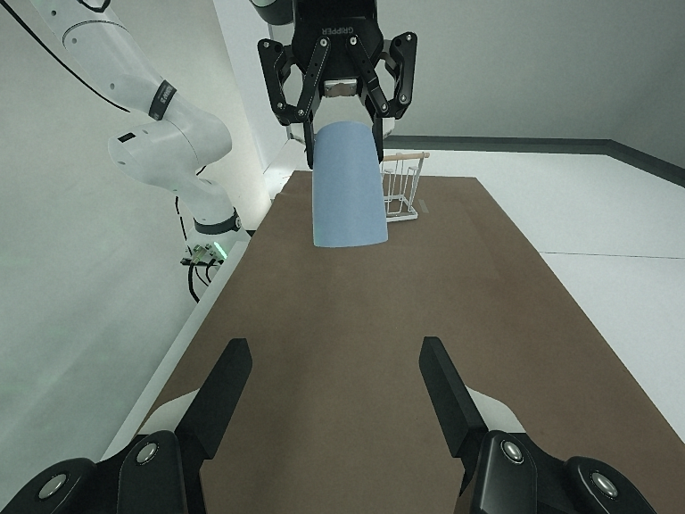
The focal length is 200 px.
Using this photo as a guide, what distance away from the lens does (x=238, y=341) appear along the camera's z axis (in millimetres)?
94

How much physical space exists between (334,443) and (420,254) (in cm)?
43.9

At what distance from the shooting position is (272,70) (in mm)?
179

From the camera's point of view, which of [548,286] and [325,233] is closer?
[325,233]

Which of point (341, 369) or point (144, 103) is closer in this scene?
point (341, 369)

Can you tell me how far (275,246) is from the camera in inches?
22.74

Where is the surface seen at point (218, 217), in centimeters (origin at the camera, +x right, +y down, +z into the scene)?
(-35.7, -11.5, 59.1)

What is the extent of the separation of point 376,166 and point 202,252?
665 mm

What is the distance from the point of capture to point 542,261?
535 mm

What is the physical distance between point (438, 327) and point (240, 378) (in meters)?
0.417

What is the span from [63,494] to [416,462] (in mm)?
372

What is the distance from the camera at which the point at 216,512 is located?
0.838ft

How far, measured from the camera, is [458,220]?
659 millimetres

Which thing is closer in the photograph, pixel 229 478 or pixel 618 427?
pixel 229 478

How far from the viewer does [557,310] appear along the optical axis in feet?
1.442

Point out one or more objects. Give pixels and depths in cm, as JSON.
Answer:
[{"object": "blue cup", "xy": [352, 187], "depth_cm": 17.5}, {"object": "white cup holder", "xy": [400, 155], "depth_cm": 56.6}]

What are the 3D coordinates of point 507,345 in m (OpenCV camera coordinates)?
(0.318, 0.171, 0.395)

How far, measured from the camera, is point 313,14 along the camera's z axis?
17.4 centimetres
